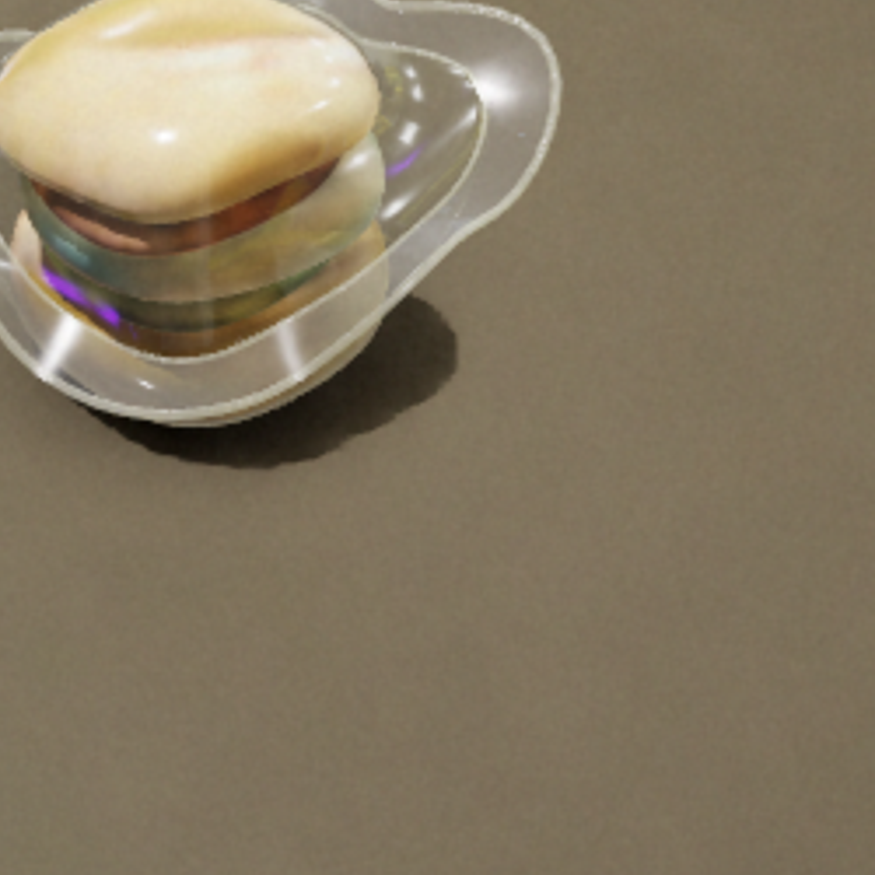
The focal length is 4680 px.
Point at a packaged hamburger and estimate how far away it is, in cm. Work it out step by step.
Location: (124, 204)
Opposite edges: (87, 2), (381, 318)
Size in pixels = √((381 - 87)² + (318 - 2)²) = 432 px
Actual size ≈ 3.0 cm
Distance = focal length × actual size / size in pixels = 4680 × 3.0 / 432 = 32.5 cm
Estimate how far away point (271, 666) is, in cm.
31.4
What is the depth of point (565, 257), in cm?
34.3
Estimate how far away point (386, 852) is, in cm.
30.2
